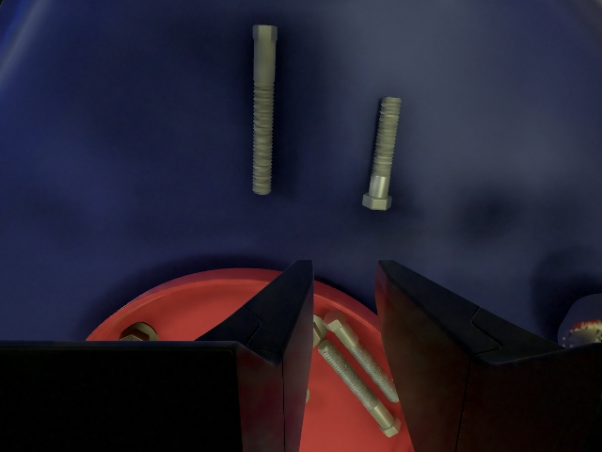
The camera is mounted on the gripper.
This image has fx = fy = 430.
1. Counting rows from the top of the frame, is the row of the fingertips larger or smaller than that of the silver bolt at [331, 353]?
Smaller
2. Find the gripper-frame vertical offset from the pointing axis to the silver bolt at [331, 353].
39 mm down
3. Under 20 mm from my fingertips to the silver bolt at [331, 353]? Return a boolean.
False
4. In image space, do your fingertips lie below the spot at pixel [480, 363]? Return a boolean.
False
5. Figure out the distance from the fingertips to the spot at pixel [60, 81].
97 mm
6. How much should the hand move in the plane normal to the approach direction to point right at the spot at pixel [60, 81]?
79 mm to the left; 47 mm up
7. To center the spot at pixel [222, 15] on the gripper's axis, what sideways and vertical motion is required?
32 mm to the left; 64 mm up
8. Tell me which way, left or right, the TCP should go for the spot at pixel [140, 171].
Left
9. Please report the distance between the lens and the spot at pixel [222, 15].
115 mm
